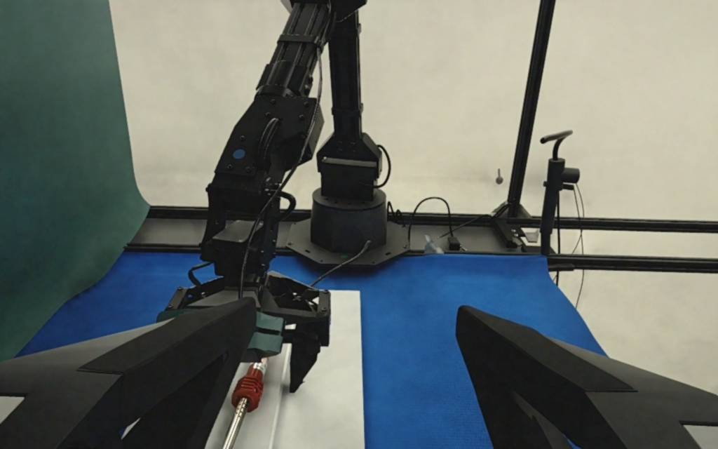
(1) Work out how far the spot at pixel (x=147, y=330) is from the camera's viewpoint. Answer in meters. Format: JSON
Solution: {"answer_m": 0.116}
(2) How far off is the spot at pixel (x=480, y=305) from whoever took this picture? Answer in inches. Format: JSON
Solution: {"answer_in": 27.8}
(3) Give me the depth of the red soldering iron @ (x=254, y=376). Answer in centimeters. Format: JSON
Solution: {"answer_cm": 46.8}
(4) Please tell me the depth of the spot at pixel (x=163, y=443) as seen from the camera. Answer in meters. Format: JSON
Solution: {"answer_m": 0.117}
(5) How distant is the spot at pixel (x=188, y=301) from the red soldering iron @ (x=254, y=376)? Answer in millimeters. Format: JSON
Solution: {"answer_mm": 94}
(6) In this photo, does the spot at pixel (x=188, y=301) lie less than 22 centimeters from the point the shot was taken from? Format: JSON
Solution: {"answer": false}
